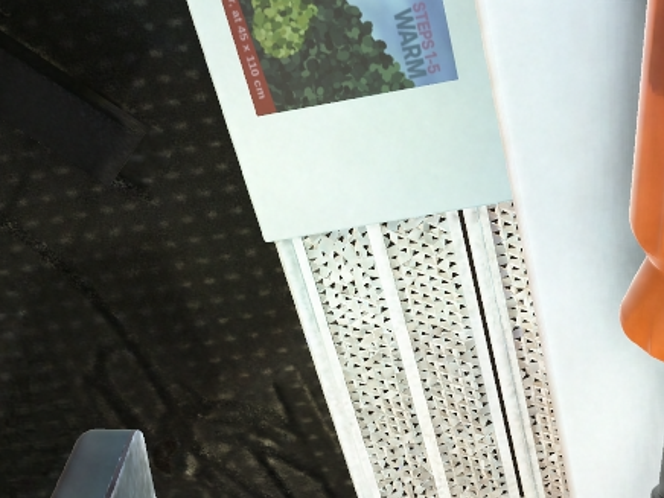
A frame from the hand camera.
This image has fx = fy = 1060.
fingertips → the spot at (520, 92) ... 9 cm
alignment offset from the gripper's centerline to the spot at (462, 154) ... 1 cm to the right, 8 cm down
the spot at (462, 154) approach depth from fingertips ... 26 cm
